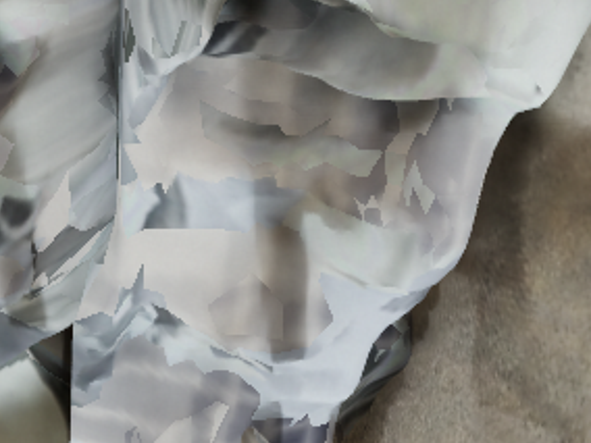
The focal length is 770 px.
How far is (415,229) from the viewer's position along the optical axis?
148 mm

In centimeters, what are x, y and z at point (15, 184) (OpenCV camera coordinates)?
(-5.9, -0.8, 15.6)

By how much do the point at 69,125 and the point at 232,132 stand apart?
3.4cm

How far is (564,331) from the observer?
0.16 meters

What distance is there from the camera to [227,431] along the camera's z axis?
17.5cm

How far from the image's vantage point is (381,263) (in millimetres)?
153

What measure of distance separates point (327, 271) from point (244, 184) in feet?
0.08

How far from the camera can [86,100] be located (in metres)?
0.16

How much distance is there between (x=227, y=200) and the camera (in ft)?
0.53

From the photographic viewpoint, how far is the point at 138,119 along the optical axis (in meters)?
0.16

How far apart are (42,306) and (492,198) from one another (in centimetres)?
10.1

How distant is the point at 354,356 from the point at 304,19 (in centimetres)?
7.3

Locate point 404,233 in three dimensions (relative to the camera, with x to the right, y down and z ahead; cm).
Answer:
(2.0, 0.3, 14.8)

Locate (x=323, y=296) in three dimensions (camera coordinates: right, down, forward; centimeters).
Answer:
(0.6, 1.6, 16.5)

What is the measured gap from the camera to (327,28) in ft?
0.52

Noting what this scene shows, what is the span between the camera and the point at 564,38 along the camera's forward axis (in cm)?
13.8

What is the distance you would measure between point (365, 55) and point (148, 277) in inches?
2.54
